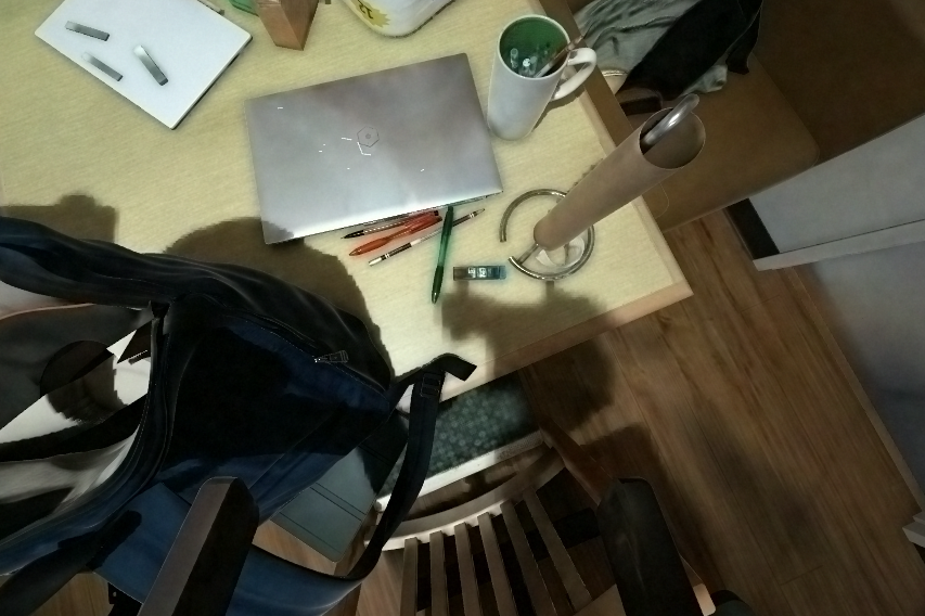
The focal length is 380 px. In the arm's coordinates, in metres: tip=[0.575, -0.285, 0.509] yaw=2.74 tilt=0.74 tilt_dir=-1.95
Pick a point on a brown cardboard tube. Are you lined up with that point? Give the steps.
Brown cardboard tube: pixel (626, 168)
Spot straight below the gripper: (439, 356)
Offset right in the image ≈ 0.139 m
Offset up in the image ≈ 0.151 m
Image right, in the arm's axes = (cos(yaw), sin(yaw)) = (cos(2.74), sin(2.74)) = (-0.920, 0.391)
Image up, in the arm's axes = (-sin(yaw), cos(yaw)) = (-0.391, -0.920)
Move = offset right · image right + offset up · image up = 0.139 · (-0.920, 0.391) + 0.151 · (-0.391, -0.920) = (-0.187, -0.085) m
New position = tip + move = (0.575, -0.285) + (-0.187, -0.085) = (0.388, -0.370) m
Length of the move = √((-0.187)² + (-0.085)²) = 0.205 m
Lined up (within 0.02 m)? 0.205 ≥ 0.02, so no
